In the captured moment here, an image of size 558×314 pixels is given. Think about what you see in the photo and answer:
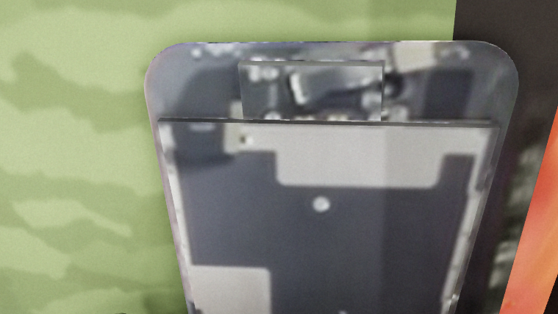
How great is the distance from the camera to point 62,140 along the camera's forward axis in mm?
82

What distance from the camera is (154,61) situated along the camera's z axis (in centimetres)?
7.0

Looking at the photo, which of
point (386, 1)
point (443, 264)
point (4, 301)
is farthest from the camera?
point (4, 301)

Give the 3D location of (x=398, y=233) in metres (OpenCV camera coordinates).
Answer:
(0.024, 0.016, 0.083)

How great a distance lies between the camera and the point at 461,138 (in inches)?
2.82

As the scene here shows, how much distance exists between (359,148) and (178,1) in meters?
0.040

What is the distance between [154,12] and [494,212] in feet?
0.257

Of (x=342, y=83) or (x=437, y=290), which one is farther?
(x=437, y=290)

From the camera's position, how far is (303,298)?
0.094 meters

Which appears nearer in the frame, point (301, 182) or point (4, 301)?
point (301, 182)

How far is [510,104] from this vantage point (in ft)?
0.228

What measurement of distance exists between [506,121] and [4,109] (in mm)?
93

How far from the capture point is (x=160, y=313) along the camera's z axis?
107 millimetres

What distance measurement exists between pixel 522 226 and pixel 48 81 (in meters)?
0.101

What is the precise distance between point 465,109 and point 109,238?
8.0 cm

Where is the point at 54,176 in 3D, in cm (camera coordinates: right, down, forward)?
(-4.8, 0.4, 8.7)

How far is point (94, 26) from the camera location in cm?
7.0

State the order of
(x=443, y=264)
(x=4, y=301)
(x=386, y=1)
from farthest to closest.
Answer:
(x=4, y=301) > (x=443, y=264) > (x=386, y=1)

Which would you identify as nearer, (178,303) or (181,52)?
(181,52)

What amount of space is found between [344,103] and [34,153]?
6.4cm

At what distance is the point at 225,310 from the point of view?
0.322ft

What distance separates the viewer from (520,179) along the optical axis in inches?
3.26

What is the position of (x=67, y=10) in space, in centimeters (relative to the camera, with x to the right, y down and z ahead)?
(-3.6, -2.5, 6.9)
